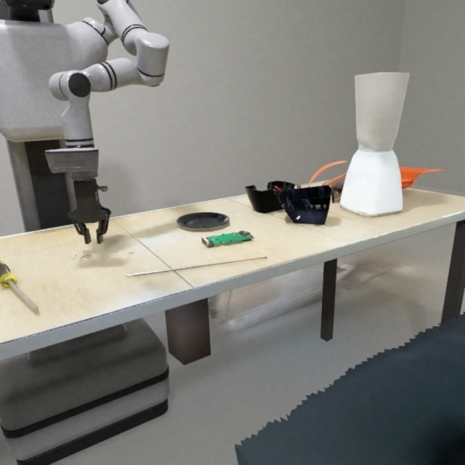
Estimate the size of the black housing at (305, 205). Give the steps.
Real size ≈ 12.4 cm
Edge pixels: (281, 205), (329, 205)
Size in the image = 329 - 281 = 48 px
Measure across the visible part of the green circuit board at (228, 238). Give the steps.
Real size ≈ 12.1 cm
Edge pixels: (202, 243), (250, 234)
Size in the image = √((250 - 202)² + (243 - 234)²) = 49 px
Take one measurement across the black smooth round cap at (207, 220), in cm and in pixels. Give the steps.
Real size ≈ 14.9 cm
Edge pixels: (175, 220), (228, 220)
Size in the image = 228 - 175 = 53 px
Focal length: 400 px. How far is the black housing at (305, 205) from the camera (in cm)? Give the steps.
Distance from the camera = focal length × real size / size in the image = 400 × 12.4 / 48 = 103.3 cm
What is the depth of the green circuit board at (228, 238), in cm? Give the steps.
Distance from the camera = focal length × real size / size in the image = 400 × 12.1 / 49 = 98.8 cm
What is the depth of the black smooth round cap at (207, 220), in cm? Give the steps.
Distance from the camera = focal length × real size / size in the image = 400 × 14.9 / 53 = 112.5 cm
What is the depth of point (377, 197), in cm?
110.6
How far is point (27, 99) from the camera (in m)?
0.929
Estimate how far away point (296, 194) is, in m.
1.125
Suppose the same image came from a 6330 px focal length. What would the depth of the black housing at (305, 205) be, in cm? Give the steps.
Distance from the camera = focal length × real size / size in the image = 6330 × 12.4 / 48 = 1635.2 cm
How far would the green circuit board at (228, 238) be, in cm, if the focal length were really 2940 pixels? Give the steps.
Distance from the camera = focal length × real size / size in the image = 2940 × 12.1 / 49 = 726.0 cm
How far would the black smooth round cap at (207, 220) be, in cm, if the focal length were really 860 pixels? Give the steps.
Distance from the camera = focal length × real size / size in the image = 860 × 14.9 / 53 = 241.8 cm
